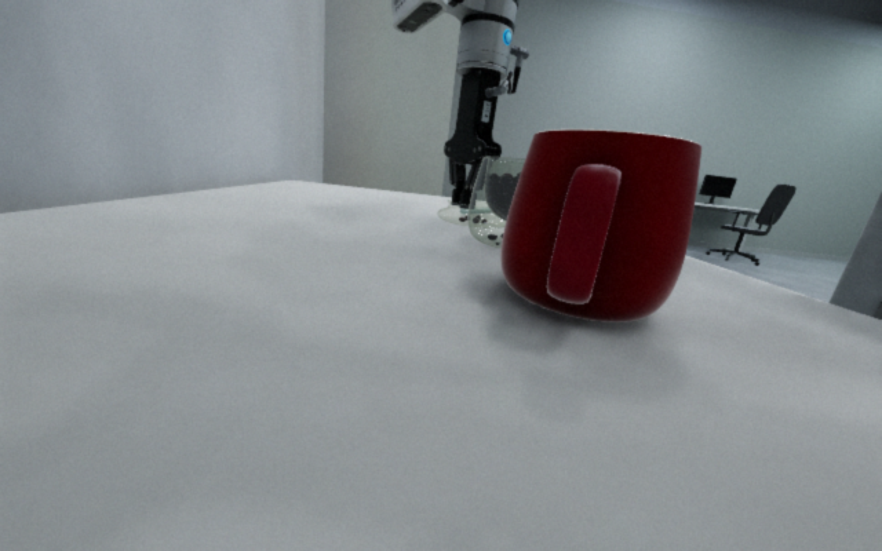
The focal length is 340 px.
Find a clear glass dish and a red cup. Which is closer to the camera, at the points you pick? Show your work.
Clear glass dish: at (460, 218), depth ≈ 39.5 cm
Red cup: at (593, 190), depth ≈ 11.9 cm
Compare the depths: 11.9 < 39.5
Closer: red cup
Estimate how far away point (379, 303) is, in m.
0.161
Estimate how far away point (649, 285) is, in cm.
15.3
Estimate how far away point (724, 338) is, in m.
0.168
